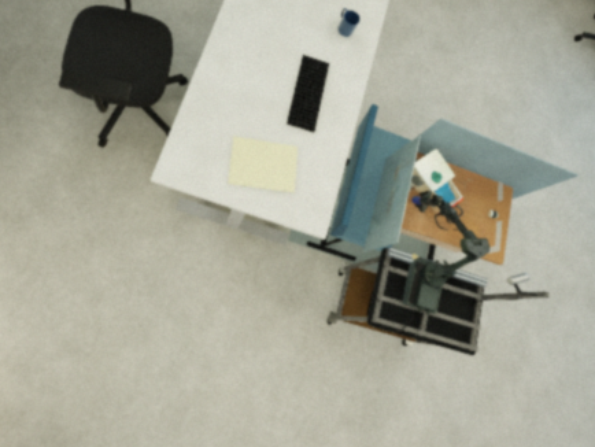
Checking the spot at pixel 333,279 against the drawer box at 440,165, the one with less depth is the drawer box at 440,165.
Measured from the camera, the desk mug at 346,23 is 1.90 m away.
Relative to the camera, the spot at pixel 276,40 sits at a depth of 1.90 m.
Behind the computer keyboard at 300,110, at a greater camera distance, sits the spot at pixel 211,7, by 0.82 m.
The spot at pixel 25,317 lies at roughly 2.08 m from the camera.
